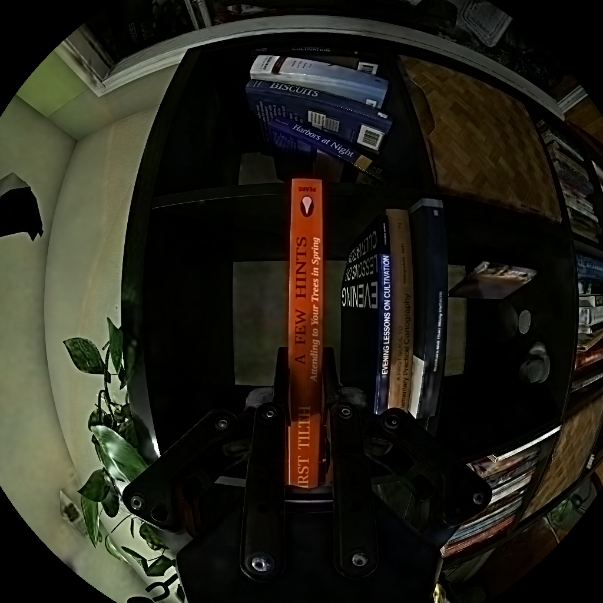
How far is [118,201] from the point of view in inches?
26.13

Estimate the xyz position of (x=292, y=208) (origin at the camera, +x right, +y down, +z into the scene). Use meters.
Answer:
(-0.005, -0.047, 0.117)

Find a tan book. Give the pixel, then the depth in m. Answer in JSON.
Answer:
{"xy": [401, 260], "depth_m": 0.247}

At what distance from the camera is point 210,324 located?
0.47 metres

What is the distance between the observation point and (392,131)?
0.31 meters

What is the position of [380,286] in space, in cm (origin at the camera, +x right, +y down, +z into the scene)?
(8.4, -1.6, 24.8)

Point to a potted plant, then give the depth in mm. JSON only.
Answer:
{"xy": [108, 441], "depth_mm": 211}

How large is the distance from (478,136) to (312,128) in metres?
0.29

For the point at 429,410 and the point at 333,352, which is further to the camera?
the point at 429,410

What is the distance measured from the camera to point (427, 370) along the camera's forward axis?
22.1 centimetres

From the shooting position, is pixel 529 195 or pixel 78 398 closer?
pixel 529 195

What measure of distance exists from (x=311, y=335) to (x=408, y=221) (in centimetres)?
21.0

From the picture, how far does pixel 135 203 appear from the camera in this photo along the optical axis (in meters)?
0.25

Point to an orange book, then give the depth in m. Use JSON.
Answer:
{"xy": [311, 223], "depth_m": 0.117}

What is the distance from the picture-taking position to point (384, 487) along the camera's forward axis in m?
0.34

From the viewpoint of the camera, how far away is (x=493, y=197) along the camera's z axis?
0.836 feet

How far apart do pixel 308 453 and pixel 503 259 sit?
24.83 inches

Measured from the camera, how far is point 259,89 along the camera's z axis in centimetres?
30.0

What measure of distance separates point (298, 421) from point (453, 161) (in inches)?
14.11

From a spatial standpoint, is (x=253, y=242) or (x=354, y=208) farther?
(x=253, y=242)
